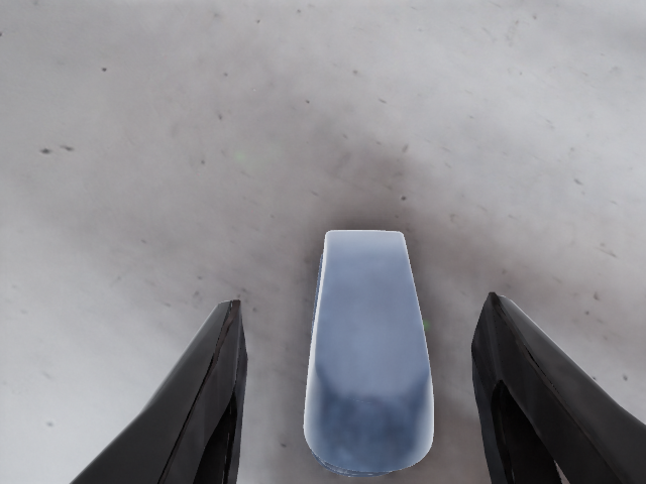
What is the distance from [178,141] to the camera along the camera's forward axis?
158 mm

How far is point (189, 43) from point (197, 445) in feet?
0.436

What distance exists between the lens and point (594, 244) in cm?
14.9

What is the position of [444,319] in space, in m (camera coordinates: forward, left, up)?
(0.147, -0.035, -0.022)

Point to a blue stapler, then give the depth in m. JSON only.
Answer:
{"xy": [382, 415], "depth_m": 0.092}

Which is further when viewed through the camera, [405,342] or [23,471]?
[23,471]

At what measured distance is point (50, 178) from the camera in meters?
0.157

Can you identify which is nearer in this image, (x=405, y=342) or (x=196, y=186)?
(x=405, y=342)

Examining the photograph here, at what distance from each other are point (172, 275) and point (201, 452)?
0.287ft

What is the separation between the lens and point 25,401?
0.480 ft

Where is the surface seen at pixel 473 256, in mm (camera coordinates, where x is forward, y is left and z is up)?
(150, -44, -4)

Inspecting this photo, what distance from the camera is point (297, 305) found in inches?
5.85

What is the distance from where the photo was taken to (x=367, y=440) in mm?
93

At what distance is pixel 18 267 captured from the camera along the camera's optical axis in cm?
15.3

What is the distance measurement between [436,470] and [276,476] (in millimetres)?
44

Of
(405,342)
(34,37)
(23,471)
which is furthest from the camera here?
(34,37)

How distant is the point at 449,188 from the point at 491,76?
0.125ft

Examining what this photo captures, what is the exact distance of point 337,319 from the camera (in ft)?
0.343
